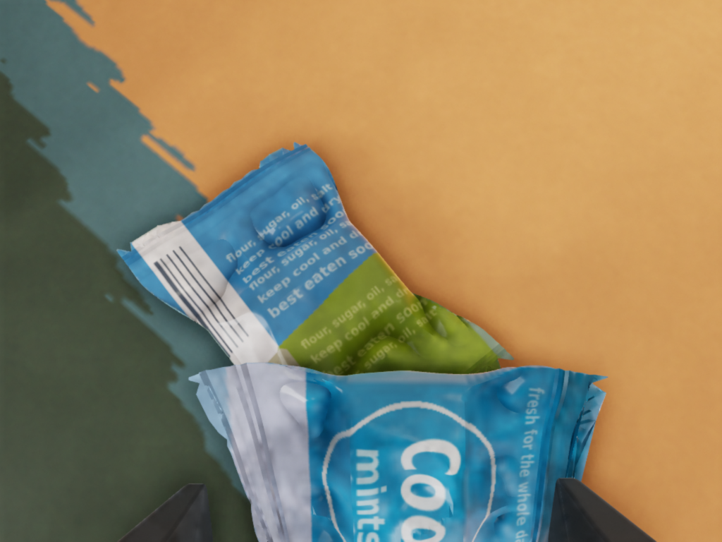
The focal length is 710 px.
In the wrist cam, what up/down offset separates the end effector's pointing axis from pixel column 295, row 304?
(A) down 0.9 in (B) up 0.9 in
B
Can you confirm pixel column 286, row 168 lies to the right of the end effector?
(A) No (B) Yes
A
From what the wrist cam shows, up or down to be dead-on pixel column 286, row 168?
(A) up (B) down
A
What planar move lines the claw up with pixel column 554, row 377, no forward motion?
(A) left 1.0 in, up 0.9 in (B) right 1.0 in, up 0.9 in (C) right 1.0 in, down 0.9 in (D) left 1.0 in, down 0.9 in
B
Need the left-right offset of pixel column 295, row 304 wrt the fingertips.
left 0.6 in
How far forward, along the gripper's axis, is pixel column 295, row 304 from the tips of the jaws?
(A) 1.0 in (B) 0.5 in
A
